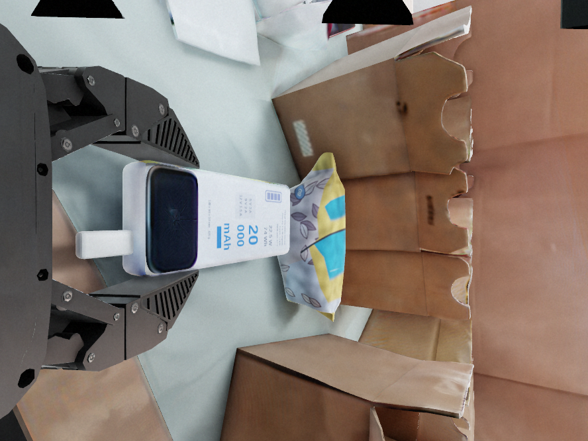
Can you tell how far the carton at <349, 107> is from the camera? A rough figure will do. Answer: around 30 centimeters
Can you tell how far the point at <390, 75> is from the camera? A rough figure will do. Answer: around 26 centimeters
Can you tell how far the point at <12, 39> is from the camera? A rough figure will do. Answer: around 6 centimeters
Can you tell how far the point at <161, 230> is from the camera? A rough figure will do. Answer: around 17 centimeters
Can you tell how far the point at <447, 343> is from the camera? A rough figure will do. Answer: around 51 centimeters
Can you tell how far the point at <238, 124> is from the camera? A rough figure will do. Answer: around 29 centimeters
